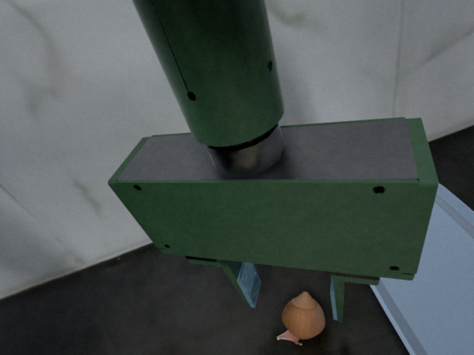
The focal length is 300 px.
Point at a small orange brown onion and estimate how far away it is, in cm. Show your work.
Pixel: (304, 326)
Opposite edges: (287, 329), (320, 307)
Apparent span = √((320 − 287)² + (329 − 307)²) = 40 px
Actual span ≈ 3.5 cm
Distance = focal length × actual span / apparent span = 300 × 3.5 / 40 = 26.2 cm
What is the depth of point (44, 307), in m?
0.38
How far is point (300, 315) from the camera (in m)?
0.25
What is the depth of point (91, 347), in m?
0.32
